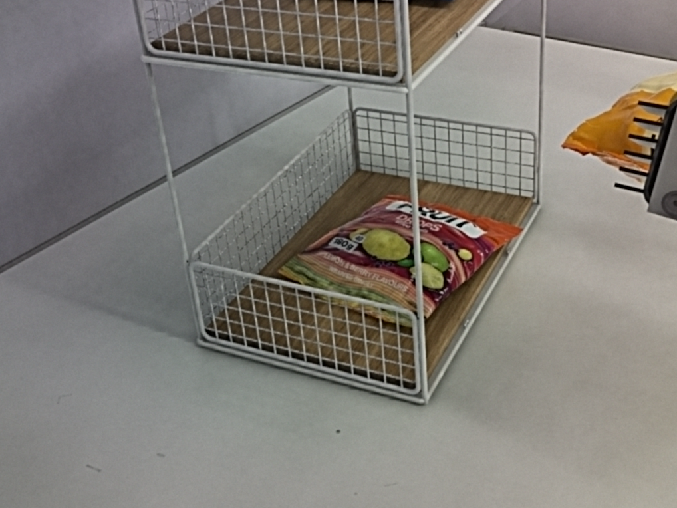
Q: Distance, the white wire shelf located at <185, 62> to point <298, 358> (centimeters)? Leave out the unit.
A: 24.3
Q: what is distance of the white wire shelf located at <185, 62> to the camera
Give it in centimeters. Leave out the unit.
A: 62.2
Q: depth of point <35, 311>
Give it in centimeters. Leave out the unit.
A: 81.8
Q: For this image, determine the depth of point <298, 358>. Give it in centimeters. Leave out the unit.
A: 73.0
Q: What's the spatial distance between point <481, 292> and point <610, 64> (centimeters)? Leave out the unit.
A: 53.3
